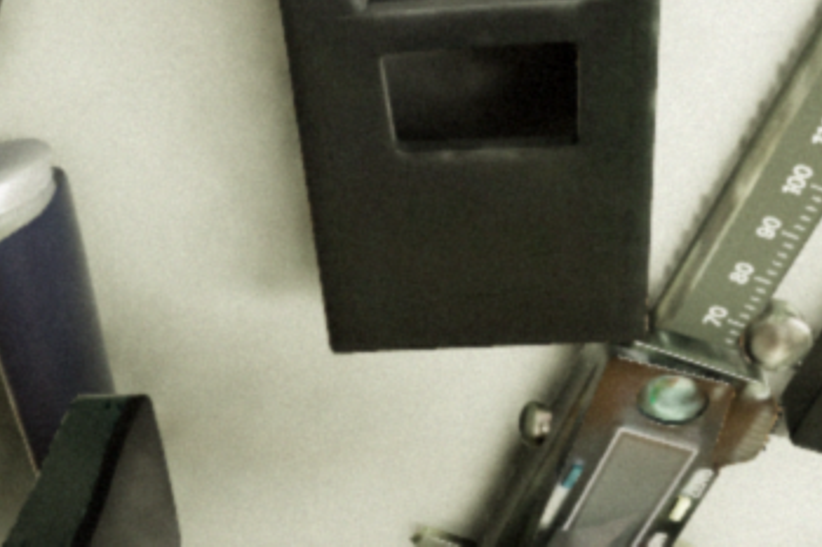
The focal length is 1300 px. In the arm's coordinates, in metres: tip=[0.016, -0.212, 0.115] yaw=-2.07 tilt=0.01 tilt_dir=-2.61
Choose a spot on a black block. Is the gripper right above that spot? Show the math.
Black block: pixel (398, 10)
Going straight down, the gripper lands at: (515, 210)
Error right in the image: about -0.014 m
Error up in the image: about 0.028 m
Image right, in the arm's axes = (cos(yaw), sin(yaw)) = (cos(-2.07), sin(-2.07)) = (-0.479, -0.878)
Image up, in the arm's axes = (-sin(yaw), cos(yaw)) = (0.878, -0.479)
Move = error right * image right + error up * image up = -0.014 * (-0.479, -0.878) + 0.028 * (0.878, -0.479) = (0.031, -0.001) m
Target = tip + move = (0.016, -0.212) + (0.031, -0.001) = (0.047, -0.213) m
Length of the move = sqrt(0.031^2 + (-0.001)^2) = 0.031 m
Lined up (within 0.02 m)? 0.031 >= 0.02, so no
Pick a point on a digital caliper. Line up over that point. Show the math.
Digital caliper: pixel (590, 451)
Going straight down, the gripper lands at: (515, 210)
Error right in the image: about 0.013 m
Error up in the image: about -0.069 m
Image right, in the arm's axes = (cos(yaw), sin(yaw)) = (cos(-2.07), sin(-2.07)) = (-0.479, -0.878)
Image up, in the arm's axes = (-sin(yaw), cos(yaw)) = (0.878, -0.479)
Move = error right * image right + error up * image up = 0.013 * (-0.479, -0.878) + (-0.069) * (0.878, -0.479) = (-0.067, 0.022) m
Target = tip + move = (0.016, -0.212) + (-0.067, 0.022) = (-0.051, -0.190) m
Length of the move = sqrt((-0.067)^2 + 0.022^2) = 0.071 m
Lined up already (within 0.02 m)? 0.071 >= 0.02, so no
